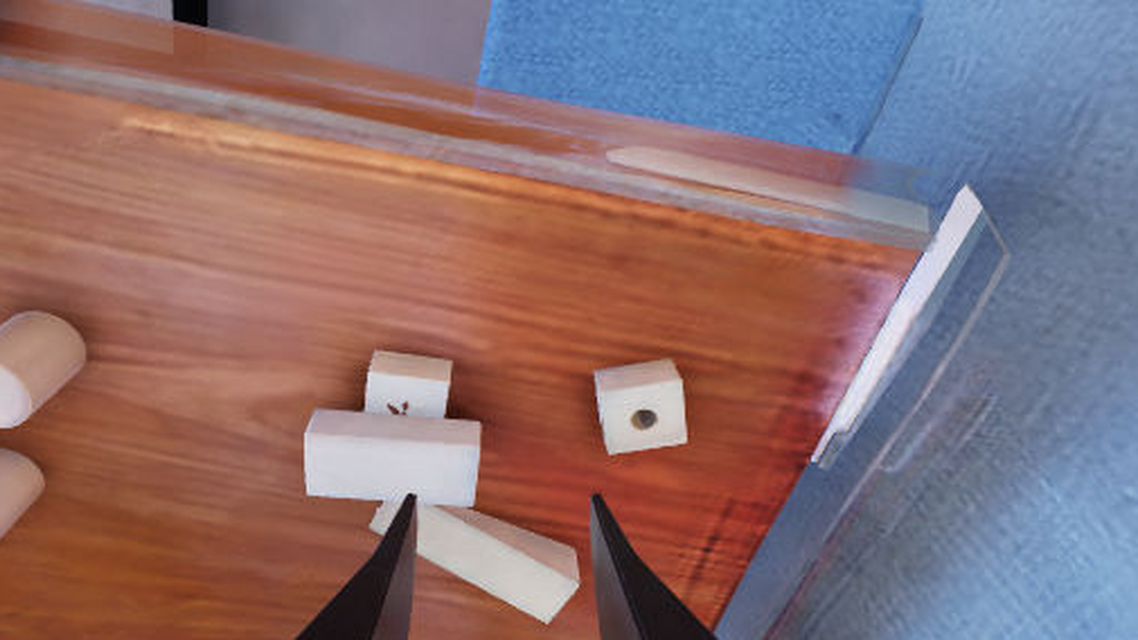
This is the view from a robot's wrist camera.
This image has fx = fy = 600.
What's the distance from my viewpoint to the small cylinder near column 7, row 363?
A. 12 in
B. 30 in
C. 19 in
D. 8 in

D

Is the small block near column 645, row 404's width under 1.9 in?
A. Yes
B. No

A

How far away does the block near column 420, row 381 sit from the point where this was shot?
A. 5 in
B. 3 in
C. 9 in
D. 15 in

C

narrower than 0.72 in, the plain white rectangular block near column 427, row 460?
A. Yes
B. No

B

